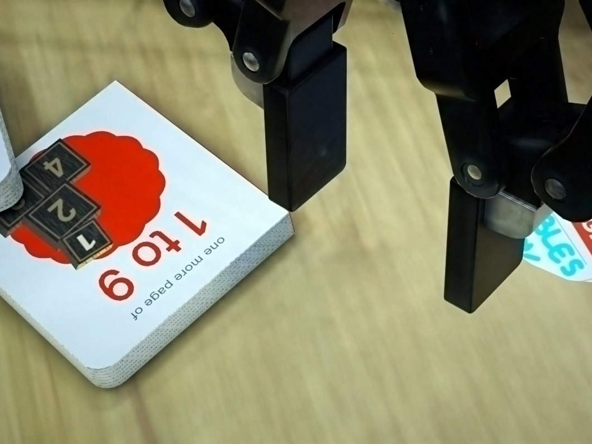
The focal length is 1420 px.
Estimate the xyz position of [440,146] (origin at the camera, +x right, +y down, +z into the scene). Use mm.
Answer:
(53, -28, 522)

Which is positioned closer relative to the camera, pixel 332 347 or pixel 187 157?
pixel 332 347

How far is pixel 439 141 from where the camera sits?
0.523 metres

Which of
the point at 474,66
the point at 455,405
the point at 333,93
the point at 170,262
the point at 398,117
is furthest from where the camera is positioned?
the point at 398,117

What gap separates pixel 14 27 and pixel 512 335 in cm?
25.4

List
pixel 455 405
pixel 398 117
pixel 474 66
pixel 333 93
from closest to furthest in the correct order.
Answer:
pixel 474 66 < pixel 333 93 < pixel 455 405 < pixel 398 117

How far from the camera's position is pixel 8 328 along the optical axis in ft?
1.647

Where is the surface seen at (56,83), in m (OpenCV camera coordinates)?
(-0.096, -0.056, 0.569)

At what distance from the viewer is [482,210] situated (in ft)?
0.948

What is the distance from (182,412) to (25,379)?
2.31 inches

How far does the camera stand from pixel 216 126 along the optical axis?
0.543m

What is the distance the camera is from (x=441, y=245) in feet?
1.626

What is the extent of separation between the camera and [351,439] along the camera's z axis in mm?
457

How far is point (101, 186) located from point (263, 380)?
0.098m

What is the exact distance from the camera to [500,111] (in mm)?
284

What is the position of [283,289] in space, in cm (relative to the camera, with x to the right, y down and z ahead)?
(-0.4, 2.3, 49.5)

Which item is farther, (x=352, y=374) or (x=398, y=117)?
(x=398, y=117)

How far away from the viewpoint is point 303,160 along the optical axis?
1.070ft

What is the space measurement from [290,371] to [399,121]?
112 mm

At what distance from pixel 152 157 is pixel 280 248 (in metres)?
0.060

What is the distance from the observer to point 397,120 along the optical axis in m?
0.532

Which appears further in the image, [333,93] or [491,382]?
[491,382]

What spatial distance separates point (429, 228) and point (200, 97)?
0.111 m
